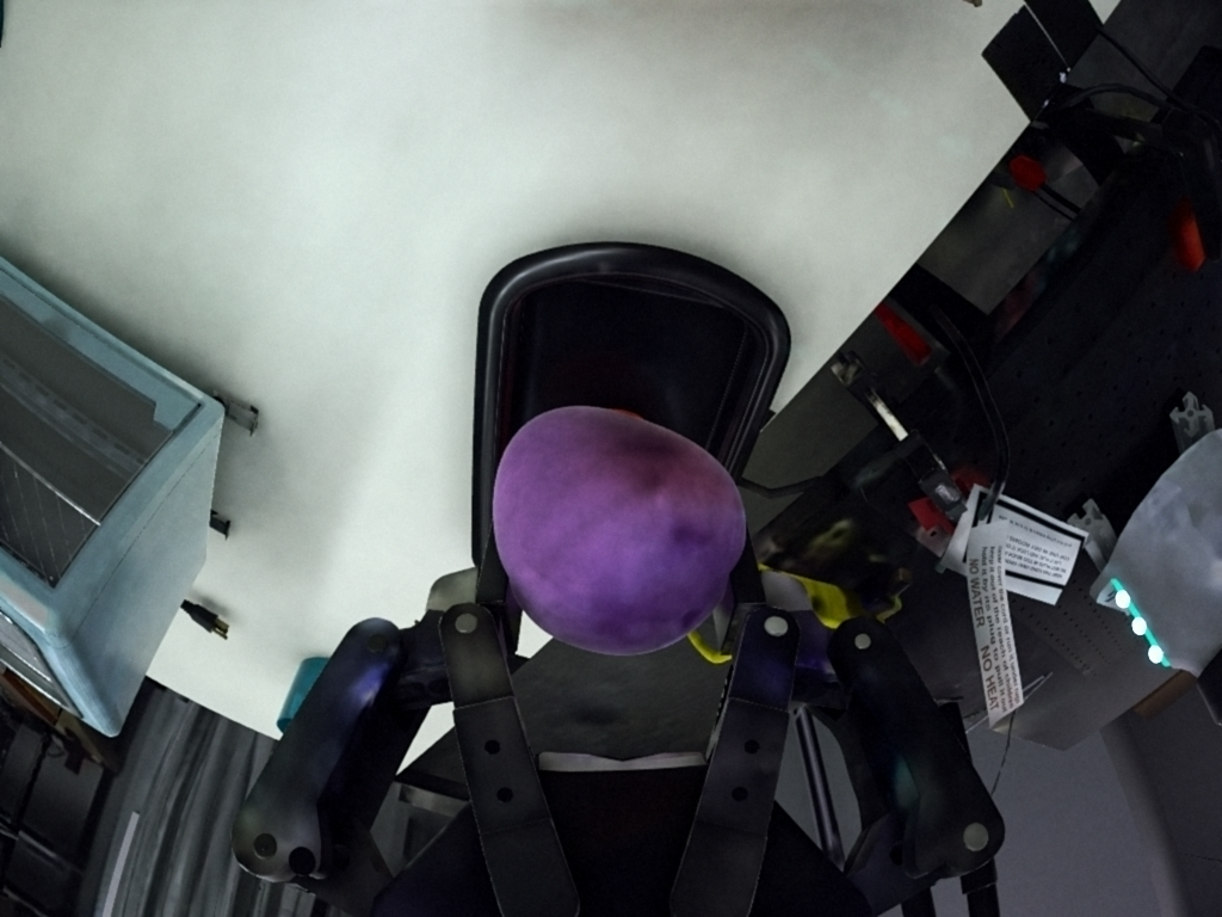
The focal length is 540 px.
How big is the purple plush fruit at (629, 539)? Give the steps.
Physical size ≈ 5.5 cm
Endpoints: (494, 494), (728, 573)
Apparent size = √((728 - 494)² + (573 - 494)²) = 247 px
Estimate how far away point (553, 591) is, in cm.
10.8
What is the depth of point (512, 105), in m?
0.206
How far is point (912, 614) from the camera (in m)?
0.374
